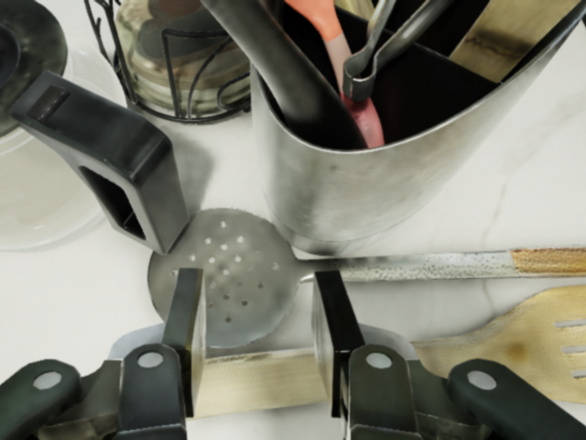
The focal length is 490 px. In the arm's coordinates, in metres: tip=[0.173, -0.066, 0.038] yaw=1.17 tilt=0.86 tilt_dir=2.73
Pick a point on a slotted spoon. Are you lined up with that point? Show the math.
Slotted spoon: at (564, 258)
Where the gripper would land if lowered straight down: (253, 363)
Gap right in the picture ≈ 0.177 m
Gap up in the picture ≈ 0.057 m
Picture right, in the arm's axes = (cos(yaw), sin(yaw)) = (cos(1.17), sin(1.17)) = (0.390, 0.921)
Picture up, in the arm's axes = (-sin(yaw), cos(yaw)) = (-0.921, 0.390)
Move = gap right * picture right + gap up * picture up = 0.177 * (0.390, 0.921) + 0.057 * (-0.921, 0.390) = (0.017, 0.185) m
Goal = tip + move = (0.173, -0.066) + (0.017, 0.185) = (0.190, 0.119) m
Length of the move = sqrt(0.017^2 + 0.185^2) = 0.186 m
Lined up (within 0.02 m)? 0.186 >= 0.02, so no
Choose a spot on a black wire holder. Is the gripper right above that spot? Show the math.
Black wire holder: at (203, 35)
Where the gripper would land if lowered straight down: (253, 363)
Gap right in the picture ≈ -0.026 m
Gap up in the picture ≈ 0.150 m
Picture right, in the arm's axes = (cos(yaw), sin(yaw)) = (cos(1.17), sin(1.17)) = (0.390, 0.921)
Picture up, in the arm's axes = (-sin(yaw), cos(yaw)) = (-0.921, 0.390)
Move = gap right * picture right + gap up * picture up = -0.026 * (0.390, 0.921) + 0.150 * (-0.921, 0.390) = (-0.148, 0.035) m
Goal = tip + move = (0.173, -0.066) + (-0.148, 0.035) = (0.025, -0.031) m
Length of the move = sqrt((-0.148)^2 + 0.035^2) = 0.152 m
Lined up (within 0.02 m)? 0.152 >= 0.02, so no
